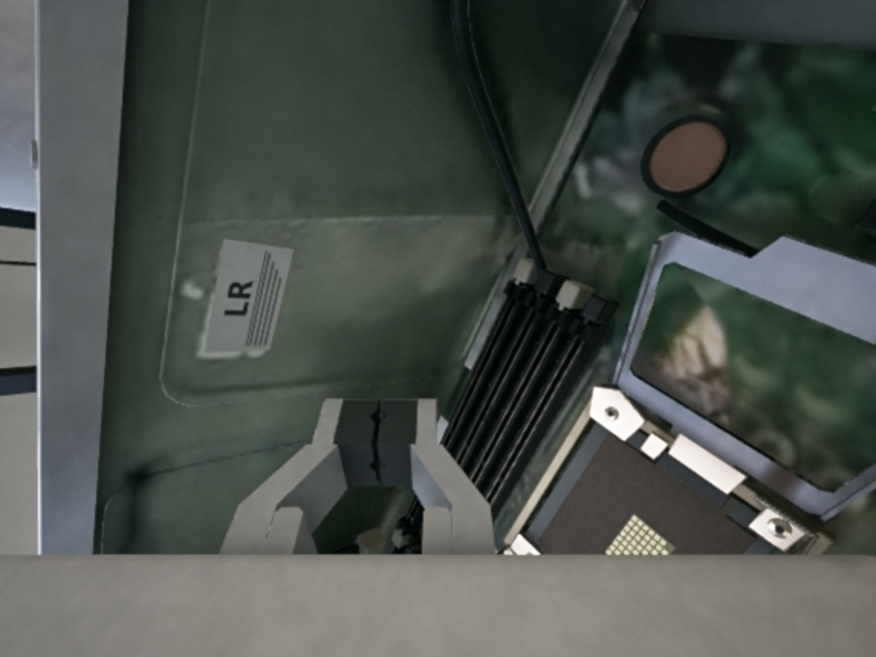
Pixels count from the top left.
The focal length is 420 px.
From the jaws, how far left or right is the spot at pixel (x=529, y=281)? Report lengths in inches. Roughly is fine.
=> My estimate is 2 in to the right.
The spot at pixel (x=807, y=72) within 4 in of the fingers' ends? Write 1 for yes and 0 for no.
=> 0
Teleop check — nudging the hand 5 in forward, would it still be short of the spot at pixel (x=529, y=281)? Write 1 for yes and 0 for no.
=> 0
